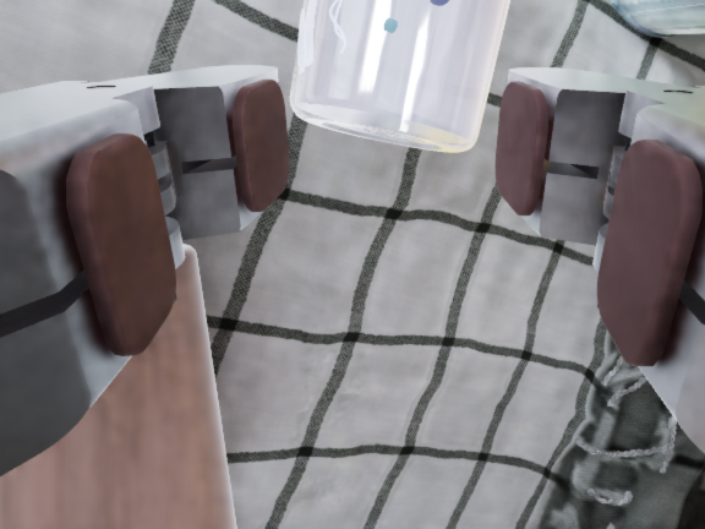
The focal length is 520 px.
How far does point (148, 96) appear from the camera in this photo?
3.88 inches

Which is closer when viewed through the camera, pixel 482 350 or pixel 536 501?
pixel 482 350

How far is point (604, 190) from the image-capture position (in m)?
0.106

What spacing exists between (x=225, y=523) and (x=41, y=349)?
0.143 m

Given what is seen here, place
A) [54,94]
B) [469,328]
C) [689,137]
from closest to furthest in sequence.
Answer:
[689,137]
[54,94]
[469,328]

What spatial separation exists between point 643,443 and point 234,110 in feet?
0.981

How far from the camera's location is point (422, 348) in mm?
261

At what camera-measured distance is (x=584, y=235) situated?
0.370ft

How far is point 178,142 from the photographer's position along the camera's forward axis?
113 mm

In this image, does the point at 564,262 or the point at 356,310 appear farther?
the point at 564,262

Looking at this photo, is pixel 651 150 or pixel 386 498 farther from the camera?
pixel 386 498

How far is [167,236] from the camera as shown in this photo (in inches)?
3.46

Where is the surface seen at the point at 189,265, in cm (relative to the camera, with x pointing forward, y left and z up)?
(17.0, 5.2, 0.0)

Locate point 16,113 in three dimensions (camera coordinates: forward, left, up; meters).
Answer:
(0.075, 0.046, 0.021)

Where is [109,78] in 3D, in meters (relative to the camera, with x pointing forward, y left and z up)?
(0.189, 0.084, 0.065)

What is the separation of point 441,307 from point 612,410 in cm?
13.5

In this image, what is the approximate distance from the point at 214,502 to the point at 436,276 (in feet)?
0.452

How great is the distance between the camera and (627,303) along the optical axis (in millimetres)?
71

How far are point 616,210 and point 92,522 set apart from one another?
6.16 inches

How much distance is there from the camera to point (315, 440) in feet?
0.822

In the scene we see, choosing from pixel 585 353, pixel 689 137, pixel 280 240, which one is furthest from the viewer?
pixel 585 353

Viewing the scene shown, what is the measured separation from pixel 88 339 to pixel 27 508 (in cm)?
11.4

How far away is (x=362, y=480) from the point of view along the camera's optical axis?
26.6cm
